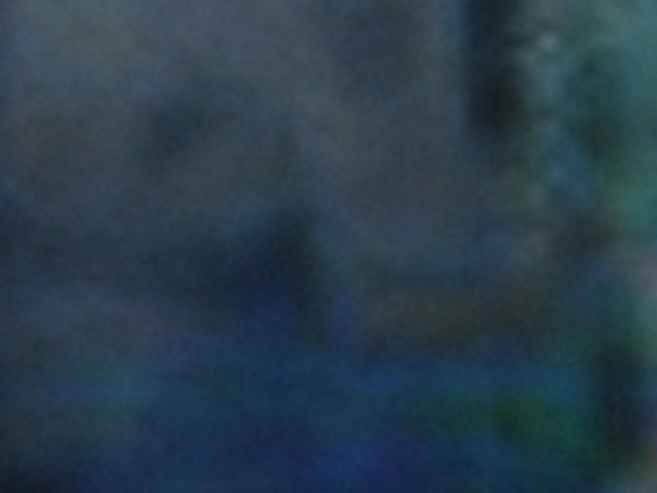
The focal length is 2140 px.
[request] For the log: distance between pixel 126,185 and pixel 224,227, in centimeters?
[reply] 0.5 cm.
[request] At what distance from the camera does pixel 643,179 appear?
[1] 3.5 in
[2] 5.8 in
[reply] [1]
